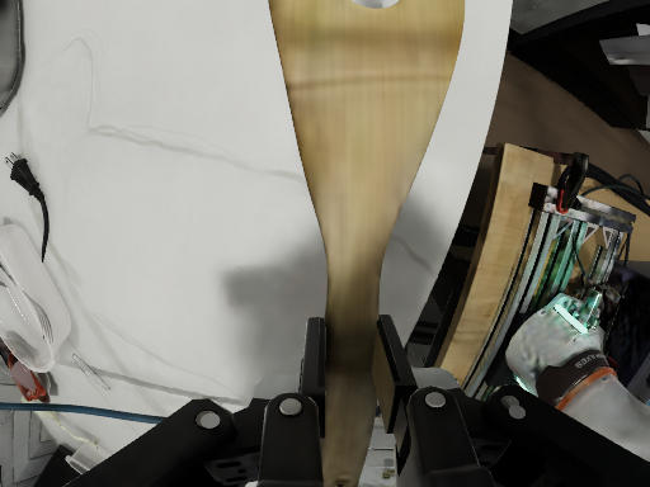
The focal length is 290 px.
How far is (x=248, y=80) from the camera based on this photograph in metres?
0.148

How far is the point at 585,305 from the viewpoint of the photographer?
1.101ft

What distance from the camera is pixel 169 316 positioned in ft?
0.680

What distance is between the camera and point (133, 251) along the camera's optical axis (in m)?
0.188

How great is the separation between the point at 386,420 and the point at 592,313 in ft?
1.634

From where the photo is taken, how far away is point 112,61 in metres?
0.137

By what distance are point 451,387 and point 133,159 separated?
216 millimetres

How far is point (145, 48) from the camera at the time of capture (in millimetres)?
136

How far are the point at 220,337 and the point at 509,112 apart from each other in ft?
4.217

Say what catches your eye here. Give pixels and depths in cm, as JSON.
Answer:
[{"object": "black power plug", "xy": [31, 187], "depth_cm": 15.7}]

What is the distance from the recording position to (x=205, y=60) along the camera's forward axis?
0.467 feet

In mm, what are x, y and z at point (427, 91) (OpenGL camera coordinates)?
(29, 42, -70)

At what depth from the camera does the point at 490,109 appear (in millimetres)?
150

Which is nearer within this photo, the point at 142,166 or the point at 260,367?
the point at 142,166

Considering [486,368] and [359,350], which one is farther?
[486,368]

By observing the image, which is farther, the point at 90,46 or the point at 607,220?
the point at 607,220

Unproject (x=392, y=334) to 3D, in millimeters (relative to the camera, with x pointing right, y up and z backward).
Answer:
(21, -28, -85)

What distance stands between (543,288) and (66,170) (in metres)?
0.652
